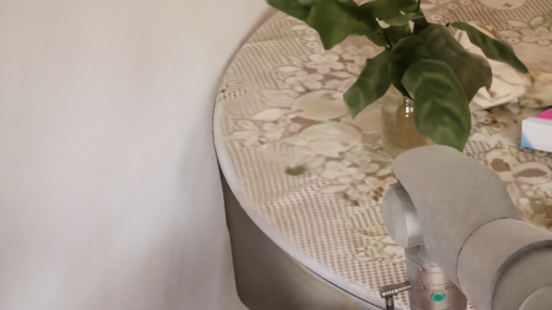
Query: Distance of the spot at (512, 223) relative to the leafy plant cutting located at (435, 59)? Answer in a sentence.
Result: The straight-line distance between the leafy plant cutting located at (435, 59) and the spot at (512, 223) is 66.2 cm.
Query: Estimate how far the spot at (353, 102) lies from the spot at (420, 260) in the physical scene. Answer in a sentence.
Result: Taking depth into account, the spot at (420, 260) and the spot at (353, 102) are 48.7 cm apart.
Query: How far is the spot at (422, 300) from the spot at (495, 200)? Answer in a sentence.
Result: The segment joining the spot at (422, 300) and the spot at (495, 200) has a length of 20.7 cm.
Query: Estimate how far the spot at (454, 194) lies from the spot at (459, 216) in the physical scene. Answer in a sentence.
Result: The segment joining the spot at (459, 216) and the spot at (454, 194) has a length of 2.6 cm.
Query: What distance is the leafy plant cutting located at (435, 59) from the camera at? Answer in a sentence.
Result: The range from the camera to the leafy plant cutting located at (435, 59) is 156.3 cm.
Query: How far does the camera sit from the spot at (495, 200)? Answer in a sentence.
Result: In camera coordinates, the spot at (495, 200) has a depth of 97.6 cm.
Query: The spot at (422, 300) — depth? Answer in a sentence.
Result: The estimated depth of the spot at (422, 300) from the camera is 115.3 cm.
